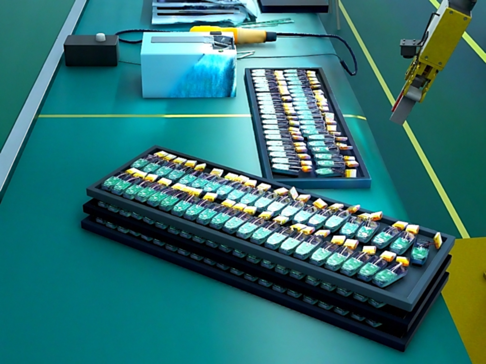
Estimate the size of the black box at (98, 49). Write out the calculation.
Real span ~ 11.7 cm
Endpoints: (64, 49), (119, 49)
Span in the image = 119 - 64 = 55 px
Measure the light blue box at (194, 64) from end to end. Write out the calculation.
Real span ~ 18.3 cm
Endpoints: (141, 65), (236, 64)
Span in the image = sqrt((236 - 141)**2 + (65 - 64)**2) = 95 px
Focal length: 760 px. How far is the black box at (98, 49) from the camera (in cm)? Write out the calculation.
Depth = focal length * real span / span in the image = 760 * 11.7 / 55 = 161.7 cm
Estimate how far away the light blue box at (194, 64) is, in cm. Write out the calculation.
Depth = focal length * real span / span in the image = 760 * 18.3 / 95 = 146.4 cm
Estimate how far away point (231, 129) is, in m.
1.374
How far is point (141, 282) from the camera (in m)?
0.979
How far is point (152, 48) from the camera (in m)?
1.473
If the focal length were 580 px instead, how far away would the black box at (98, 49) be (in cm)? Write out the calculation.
Depth = focal length * real span / span in the image = 580 * 11.7 / 55 = 123.4 cm
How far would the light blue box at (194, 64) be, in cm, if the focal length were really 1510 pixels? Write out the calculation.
Depth = focal length * real span / span in the image = 1510 * 18.3 / 95 = 290.9 cm
